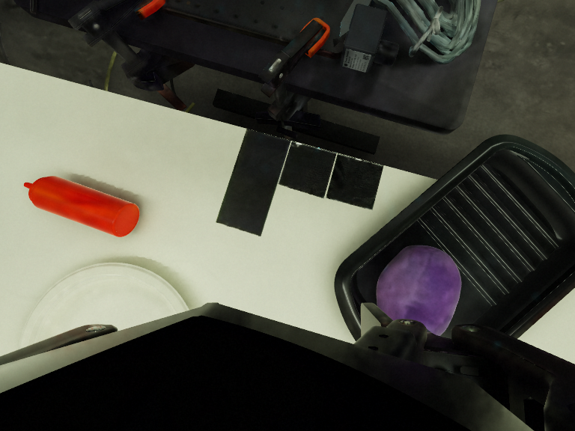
Input: What depth does the camera see the red bottle at <68, 202> at?
A. 0.56 meters
B. 0.27 meters
Output: B
Input: What depth does the camera see point <198, 31> at?
A. 0.36 meters
B. 0.15 meters
C. 0.23 meters
D. 0.56 meters
Output: A
Input: What depth does the camera see point <195, 324> at? Give it in metres. Round it.
Output: 0.02 meters
Input: What depth does the camera see point <118, 77> at?
A. 0.80 meters
B. 0.55 meters
C. 1.16 meters
Output: C
Input: What depth does the camera see point <359, 102> at?
A. 0.48 meters
B. 0.33 meters
Output: B
Input: What depth does the camera see point <32, 314> at?
A. 0.28 meters
B. 0.52 meters
Output: A
Input: Does point <305, 45> lie beyond 0.71 meters of the camera?
A. No
B. Yes
Output: A
